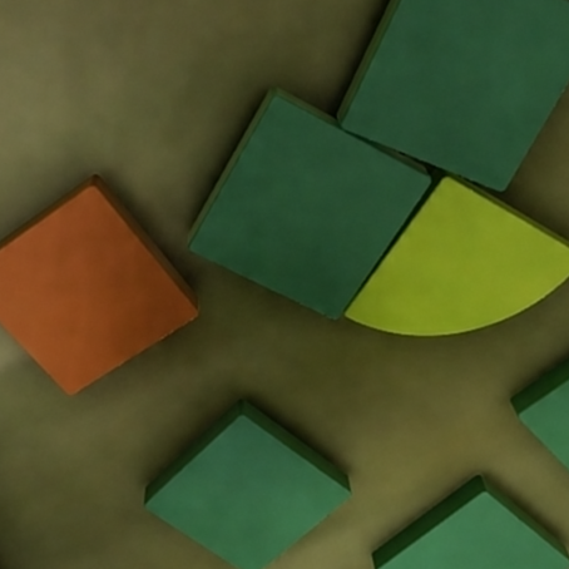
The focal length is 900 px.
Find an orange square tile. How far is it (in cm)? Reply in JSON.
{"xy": [90, 246], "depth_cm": 13.0}
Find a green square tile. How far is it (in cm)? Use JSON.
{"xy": [222, 491], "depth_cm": 15.3}
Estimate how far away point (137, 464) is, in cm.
15.6
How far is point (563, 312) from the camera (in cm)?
14.2
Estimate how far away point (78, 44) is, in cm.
12.1
